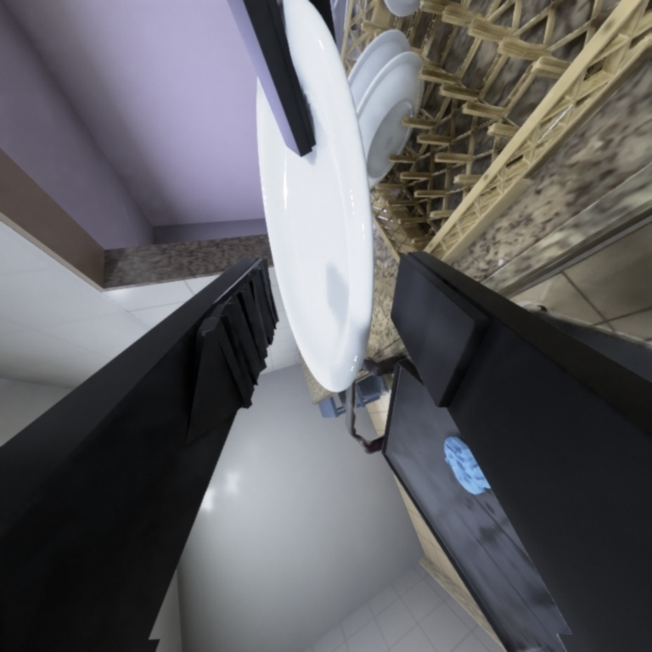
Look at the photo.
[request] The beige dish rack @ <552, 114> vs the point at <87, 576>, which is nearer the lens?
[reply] the point at <87, 576>
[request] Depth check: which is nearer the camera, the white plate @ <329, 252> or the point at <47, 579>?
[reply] the point at <47, 579>
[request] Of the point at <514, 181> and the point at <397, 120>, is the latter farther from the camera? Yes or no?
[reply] yes
